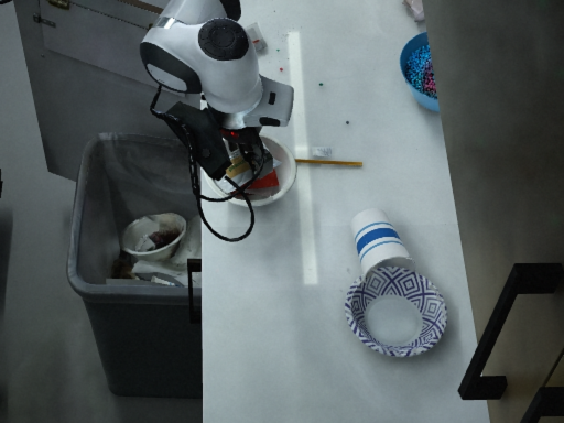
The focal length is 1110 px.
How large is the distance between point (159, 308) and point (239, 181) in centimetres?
50.2

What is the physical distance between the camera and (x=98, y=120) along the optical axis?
8.410 ft

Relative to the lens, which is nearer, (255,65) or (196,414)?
(255,65)

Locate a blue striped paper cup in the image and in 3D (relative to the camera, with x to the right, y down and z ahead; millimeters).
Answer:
(368, 229), at (140, 29, 1793)

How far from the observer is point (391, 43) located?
6.949 feet

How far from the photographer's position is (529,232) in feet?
2.970

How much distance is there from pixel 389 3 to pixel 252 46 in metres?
0.690

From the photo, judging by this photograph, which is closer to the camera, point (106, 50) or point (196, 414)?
point (106, 50)

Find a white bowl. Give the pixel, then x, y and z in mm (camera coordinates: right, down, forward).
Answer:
(156, 229), at (-285, 41, 2531)

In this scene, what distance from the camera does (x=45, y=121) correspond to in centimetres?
265.6

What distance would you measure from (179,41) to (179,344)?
37.58 inches

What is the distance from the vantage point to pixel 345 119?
200.7 centimetres

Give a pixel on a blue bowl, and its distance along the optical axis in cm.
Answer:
[414,43], 204.3 cm

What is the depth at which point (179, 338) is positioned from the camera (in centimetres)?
234.0

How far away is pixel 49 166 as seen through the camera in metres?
2.814

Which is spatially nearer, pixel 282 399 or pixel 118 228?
pixel 282 399

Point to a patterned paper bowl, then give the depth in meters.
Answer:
[411, 308], 1.791 meters

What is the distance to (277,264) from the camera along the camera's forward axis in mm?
1827

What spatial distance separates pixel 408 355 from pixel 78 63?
3.621 ft

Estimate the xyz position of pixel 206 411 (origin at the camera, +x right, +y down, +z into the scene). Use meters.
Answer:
(-0.114, 0.302, 1.675)

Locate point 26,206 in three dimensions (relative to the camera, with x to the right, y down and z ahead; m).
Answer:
(-0.666, -0.013, 2.896)
